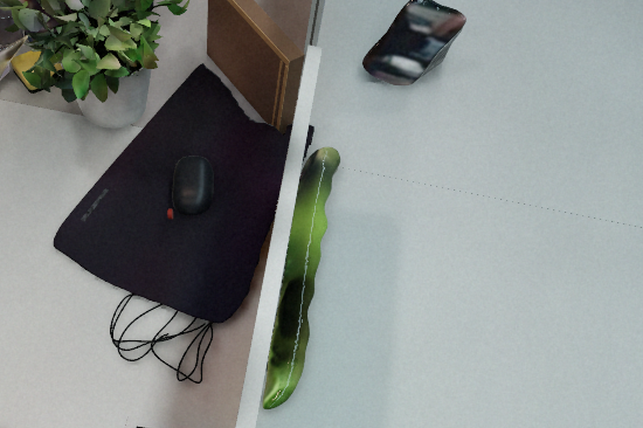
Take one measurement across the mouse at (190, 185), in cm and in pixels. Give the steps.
True size: about 6.3 cm
Opposite edges: (173, 185), (213, 185)
Apparent size = 213 - 173 = 40 px
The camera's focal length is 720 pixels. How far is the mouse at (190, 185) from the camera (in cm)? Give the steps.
Depth = focal length * true size / apparent size = 720 * 6.3 / 40 = 113.4 cm
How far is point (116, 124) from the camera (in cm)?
120.0
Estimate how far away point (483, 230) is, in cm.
121.4
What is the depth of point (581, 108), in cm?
138.3
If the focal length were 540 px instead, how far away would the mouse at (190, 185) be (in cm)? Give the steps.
Depth = focal length * true size / apparent size = 540 * 6.3 / 40 = 85.0 cm
